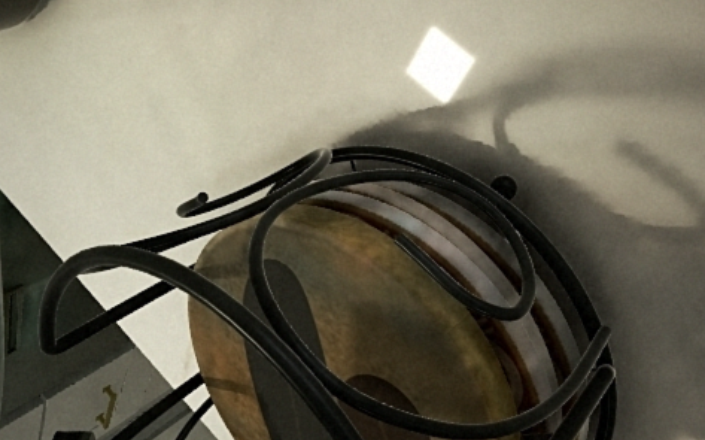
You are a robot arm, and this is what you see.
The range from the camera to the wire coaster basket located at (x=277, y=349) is 10 centimetres.
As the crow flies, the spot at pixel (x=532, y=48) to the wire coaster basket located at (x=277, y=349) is 9 centimetres.
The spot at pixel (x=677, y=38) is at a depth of 13 centimetres.
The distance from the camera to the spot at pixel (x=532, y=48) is 14 centimetres.
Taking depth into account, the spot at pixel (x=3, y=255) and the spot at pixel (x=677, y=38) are 81 centimetres apart.
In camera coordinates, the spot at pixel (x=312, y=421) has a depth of 17 centimetres.
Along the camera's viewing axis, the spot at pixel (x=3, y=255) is 78 centimetres out.
